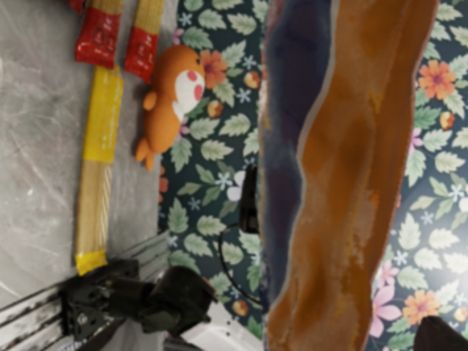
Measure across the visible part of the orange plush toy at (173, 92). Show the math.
True span ≈ 23.3 cm
Edge pixels: (147, 170), (189, 47)
Span in the image = √((189 − 147)² + (170 − 47)²) = 130 px
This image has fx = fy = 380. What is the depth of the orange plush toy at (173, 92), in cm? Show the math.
Distance = focal length × true span ÷ span in the image = 380 × 23.3 ÷ 130 = 68.1 cm
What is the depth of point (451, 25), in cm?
78.1
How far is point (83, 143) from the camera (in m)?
0.454
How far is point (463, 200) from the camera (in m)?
0.753
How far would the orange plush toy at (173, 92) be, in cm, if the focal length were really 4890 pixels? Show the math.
Distance = focal length × true span ÷ span in the image = 4890 × 23.3 ÷ 130 = 876.4 cm
